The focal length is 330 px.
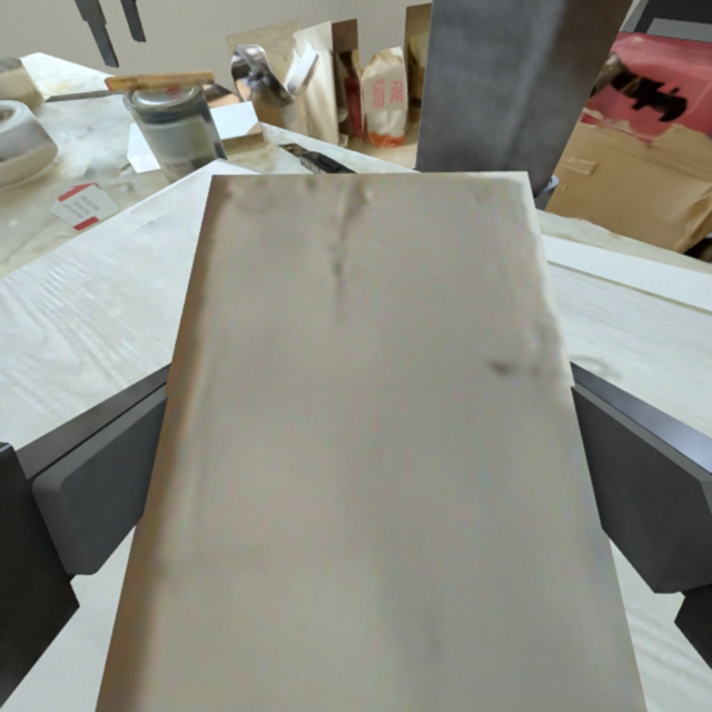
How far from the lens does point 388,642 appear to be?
0.142ft

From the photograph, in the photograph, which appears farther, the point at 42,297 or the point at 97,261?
the point at 97,261

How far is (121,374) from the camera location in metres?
0.18

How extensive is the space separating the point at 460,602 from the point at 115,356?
0.21 m

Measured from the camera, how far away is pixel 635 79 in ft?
2.41

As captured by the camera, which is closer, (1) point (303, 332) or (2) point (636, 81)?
(1) point (303, 332)

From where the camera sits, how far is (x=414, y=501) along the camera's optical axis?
0.05 m

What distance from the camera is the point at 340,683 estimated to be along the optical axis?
4.2cm

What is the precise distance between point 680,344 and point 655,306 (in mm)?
30

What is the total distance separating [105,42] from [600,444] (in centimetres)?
64.5

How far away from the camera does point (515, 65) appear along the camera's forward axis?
30.0 centimetres

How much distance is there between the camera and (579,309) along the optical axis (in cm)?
20.6

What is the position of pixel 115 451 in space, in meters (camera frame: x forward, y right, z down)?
(0.044, -0.032, 0.013)

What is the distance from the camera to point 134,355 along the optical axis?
0.19 meters

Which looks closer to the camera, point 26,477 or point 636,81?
point 26,477

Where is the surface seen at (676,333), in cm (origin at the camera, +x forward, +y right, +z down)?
(19.5, 18.9, -1.3)

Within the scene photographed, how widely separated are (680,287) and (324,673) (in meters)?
0.35
